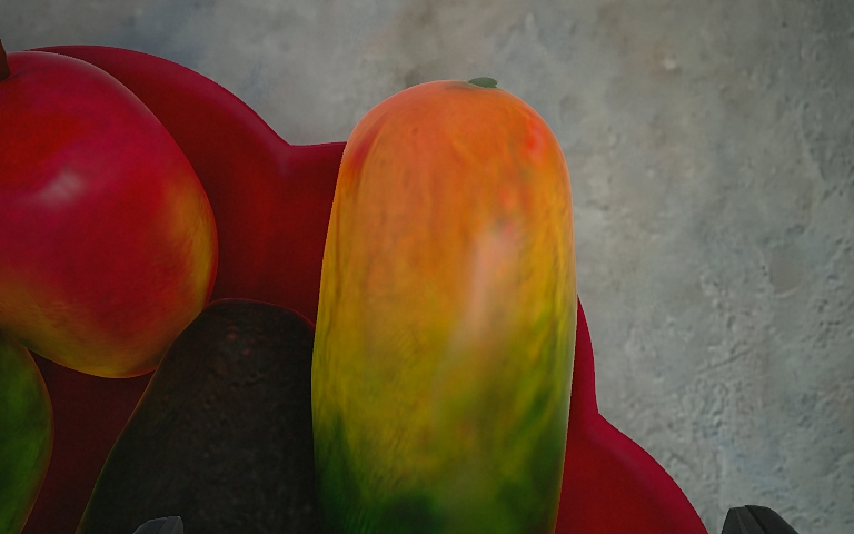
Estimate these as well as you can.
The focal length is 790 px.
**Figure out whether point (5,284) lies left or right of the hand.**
left

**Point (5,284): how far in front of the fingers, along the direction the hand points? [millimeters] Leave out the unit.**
53

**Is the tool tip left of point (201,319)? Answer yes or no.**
no

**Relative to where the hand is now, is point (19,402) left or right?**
left

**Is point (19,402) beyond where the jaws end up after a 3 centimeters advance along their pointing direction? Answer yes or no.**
yes

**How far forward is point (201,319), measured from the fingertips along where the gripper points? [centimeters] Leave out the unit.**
7.2

